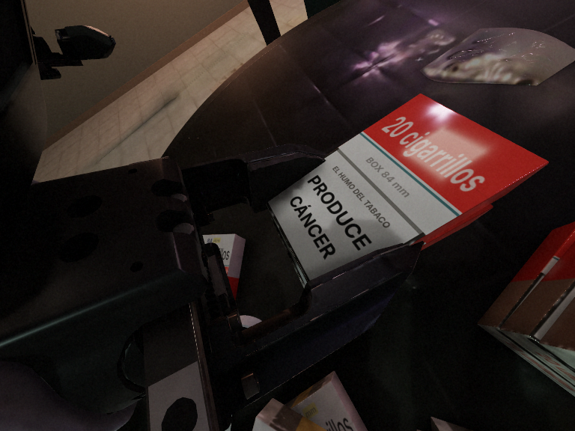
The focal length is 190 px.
Let me know the depth of the translucent wrapper scrap at x=464, y=63. (in mm) -> 208
Of the spot at pixel x=305, y=412 and the cigarette pack at x=424, y=139, which sits deeper in the scene? -> spot at pixel x=305, y=412
I want to know how far the spot at pixel x=567, y=231 is from the camera. (in mm) -> 124
Is the spot at pixel x=452, y=412 more remote from the camera than the spot at pixel x=494, y=4? -> No.
please estimate depth for the spot at pixel x=356, y=240
(in mm) -> 73
depth from camera for the spot at pixel x=63, y=389
(in mm) -> 33
Say the depth of the spot at pixel x=526, y=16. (in mm) -> 219
